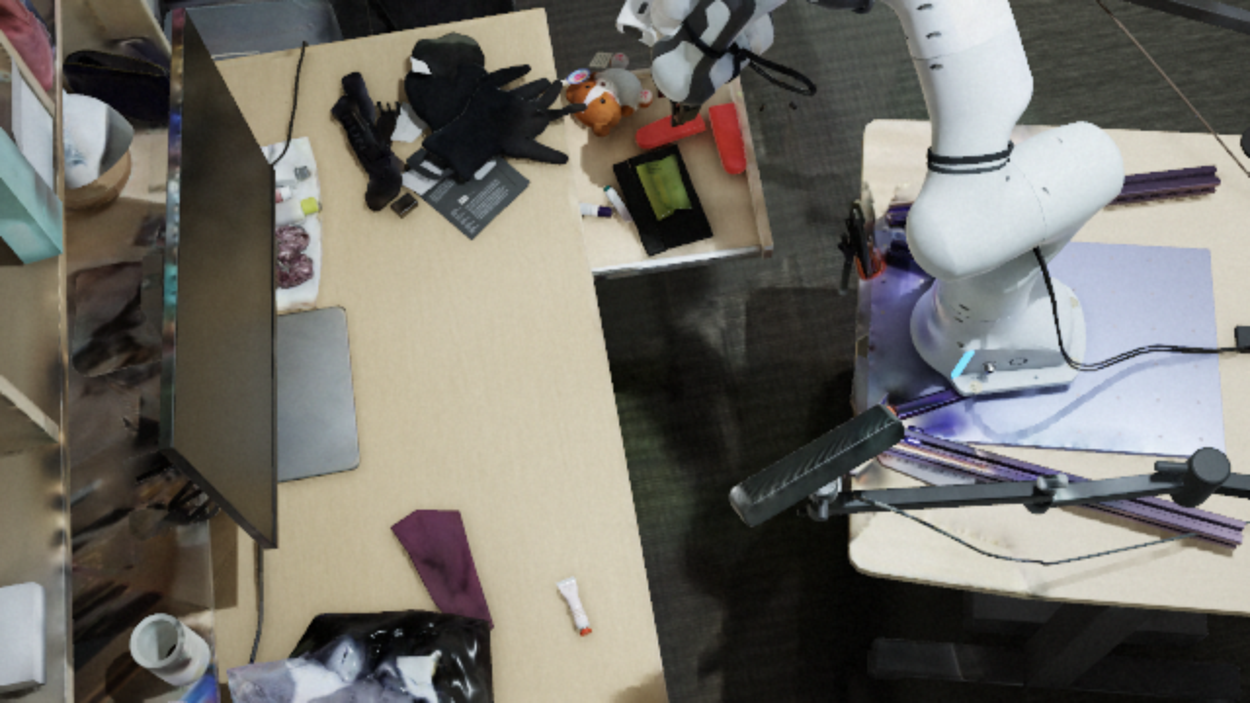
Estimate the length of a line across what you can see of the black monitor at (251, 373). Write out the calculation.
Physical size ≈ 58.8 cm
Endpoints: (212, 58), (273, 548)
Size in pixels = √((273 − 212)² + (548 − 58)²) = 494 px
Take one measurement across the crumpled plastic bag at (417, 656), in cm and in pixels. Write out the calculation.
Physical size ≈ 25.5 cm
Endpoints: (289, 656), (492, 656)
Size in pixels = 492 − 289 = 203 px
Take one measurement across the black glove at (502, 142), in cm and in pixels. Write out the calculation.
Physical size ≈ 27.4 cm
Endpoints: (439, 212), (559, 80)
Size in pixels = √((559 − 439)² + (212 − 80)²) = 178 px
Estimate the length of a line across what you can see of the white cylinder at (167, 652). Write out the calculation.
Physical size ≈ 6.7 cm
Endpoints: (152, 673), (187, 627)
Size in pixels = √((187 − 152)² + (673 − 627)²) = 58 px
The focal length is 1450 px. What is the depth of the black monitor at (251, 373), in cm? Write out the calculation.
Depth = focal length × physical size ÷ size in pixels = 1450 × 58.8 ÷ 494 = 172.6 cm
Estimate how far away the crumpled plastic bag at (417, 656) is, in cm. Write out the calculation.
Depth = focal length × physical size ÷ size in pixels = 1450 × 25.5 ÷ 203 = 182.1 cm
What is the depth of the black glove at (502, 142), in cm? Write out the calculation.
Depth = focal length × physical size ÷ size in pixels = 1450 × 27.4 ÷ 178 = 223.2 cm
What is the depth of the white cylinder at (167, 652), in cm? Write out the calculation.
Depth = focal length × physical size ÷ size in pixels = 1450 × 6.7 ÷ 58 = 167.5 cm
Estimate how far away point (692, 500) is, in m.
2.70
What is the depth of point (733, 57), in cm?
186.9
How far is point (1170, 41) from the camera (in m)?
3.07
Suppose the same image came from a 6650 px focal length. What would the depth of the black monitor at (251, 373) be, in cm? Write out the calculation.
Depth = focal length × physical size ÷ size in pixels = 6650 × 58.8 ÷ 494 = 791.5 cm
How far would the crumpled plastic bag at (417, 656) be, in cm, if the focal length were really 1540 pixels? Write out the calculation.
Depth = focal length × physical size ÷ size in pixels = 1540 × 25.5 ÷ 203 = 193.4 cm
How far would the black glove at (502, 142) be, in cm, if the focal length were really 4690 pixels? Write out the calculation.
Depth = focal length × physical size ÷ size in pixels = 4690 × 27.4 ÷ 178 = 721.9 cm
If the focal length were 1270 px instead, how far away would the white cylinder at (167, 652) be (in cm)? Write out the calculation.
Depth = focal length × physical size ÷ size in pixels = 1270 × 6.7 ÷ 58 = 146.7 cm
